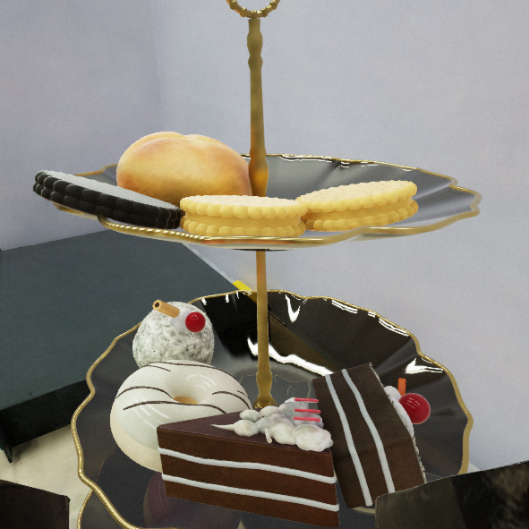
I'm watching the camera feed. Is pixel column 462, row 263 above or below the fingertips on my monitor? above
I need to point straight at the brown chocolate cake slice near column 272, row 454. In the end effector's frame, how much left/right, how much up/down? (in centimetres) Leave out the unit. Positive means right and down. (1.6, 2.5)
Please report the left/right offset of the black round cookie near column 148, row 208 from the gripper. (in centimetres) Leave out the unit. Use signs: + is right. -2.6
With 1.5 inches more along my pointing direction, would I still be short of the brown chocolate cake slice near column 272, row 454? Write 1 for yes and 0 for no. 1
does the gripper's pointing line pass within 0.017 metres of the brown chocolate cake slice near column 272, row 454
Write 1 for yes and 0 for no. 0
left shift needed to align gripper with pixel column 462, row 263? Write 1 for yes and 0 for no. 0
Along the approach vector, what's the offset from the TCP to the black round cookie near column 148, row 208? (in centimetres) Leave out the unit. 3.6
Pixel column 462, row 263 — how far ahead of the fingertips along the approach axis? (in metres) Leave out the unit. 0.212
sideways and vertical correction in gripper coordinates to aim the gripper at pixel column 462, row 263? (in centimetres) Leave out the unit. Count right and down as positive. (17.6, -2.8)
